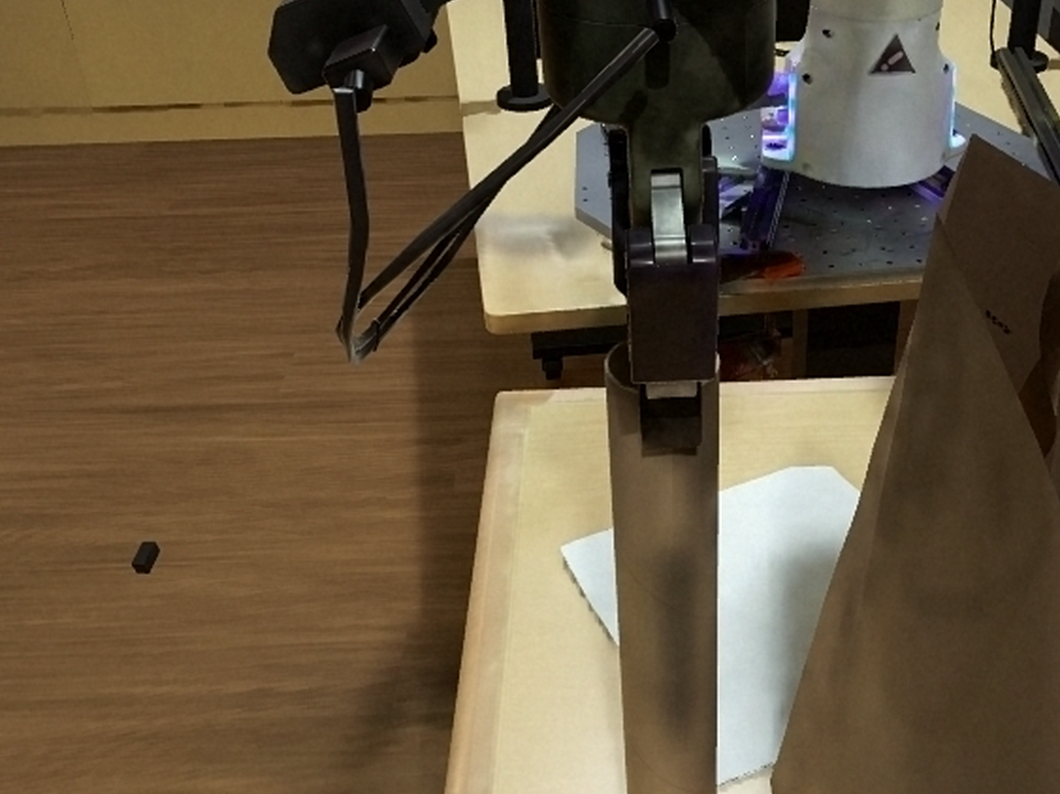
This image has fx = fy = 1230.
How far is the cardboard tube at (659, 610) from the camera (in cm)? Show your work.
Physical size ≈ 4.1 cm
Endpoints: (618, 610), (716, 610)
Apparent size = 716 − 618 = 98 px
Depth = focal length × physical size / apparent size = 1230 × 4.1 / 98 = 51.5 cm
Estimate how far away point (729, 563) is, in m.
0.765
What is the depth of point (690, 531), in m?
0.474
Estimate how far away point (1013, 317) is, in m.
0.442
